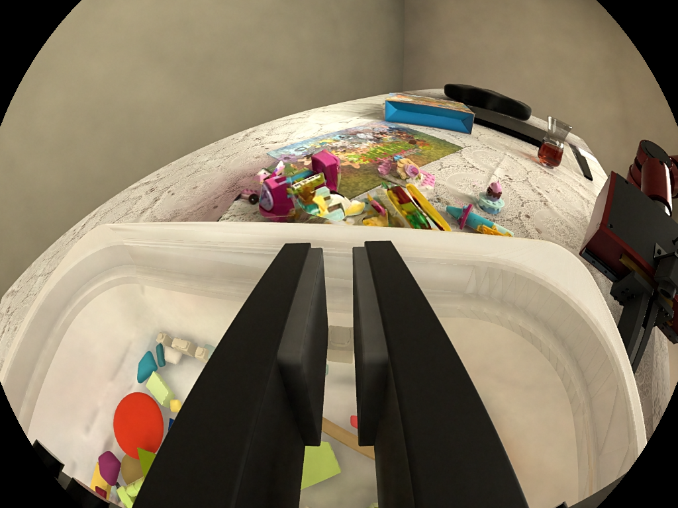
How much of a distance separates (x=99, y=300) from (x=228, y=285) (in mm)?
110

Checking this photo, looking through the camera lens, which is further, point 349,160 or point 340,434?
point 349,160

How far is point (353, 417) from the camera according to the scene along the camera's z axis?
115mm

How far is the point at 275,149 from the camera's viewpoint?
0.411 meters

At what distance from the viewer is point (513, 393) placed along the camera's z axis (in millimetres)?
95

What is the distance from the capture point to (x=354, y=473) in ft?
0.312

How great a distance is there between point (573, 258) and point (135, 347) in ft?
0.929

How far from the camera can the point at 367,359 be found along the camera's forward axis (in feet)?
0.089

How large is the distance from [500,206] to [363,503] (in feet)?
1.006

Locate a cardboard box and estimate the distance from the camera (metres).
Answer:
(453, 119), 0.485 metres

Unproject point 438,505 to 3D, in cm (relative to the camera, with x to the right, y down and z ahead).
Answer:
(0.7, 1.8, 1.0)

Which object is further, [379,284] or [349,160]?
[349,160]

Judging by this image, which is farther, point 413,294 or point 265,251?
point 265,251

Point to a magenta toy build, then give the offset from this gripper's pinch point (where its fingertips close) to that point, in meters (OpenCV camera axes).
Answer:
[284,185], offset (-0.050, -0.073, 0.153)

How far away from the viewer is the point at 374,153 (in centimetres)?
37.6

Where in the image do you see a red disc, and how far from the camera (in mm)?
[132, 421], 90 mm

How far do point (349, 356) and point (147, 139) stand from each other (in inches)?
78.82

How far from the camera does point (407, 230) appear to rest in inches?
3.79

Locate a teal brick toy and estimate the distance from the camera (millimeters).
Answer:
(480,224), 227 millimeters

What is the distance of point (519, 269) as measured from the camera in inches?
3.12

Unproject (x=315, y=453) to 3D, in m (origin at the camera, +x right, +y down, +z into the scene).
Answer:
(-0.012, 0.099, 0.095)
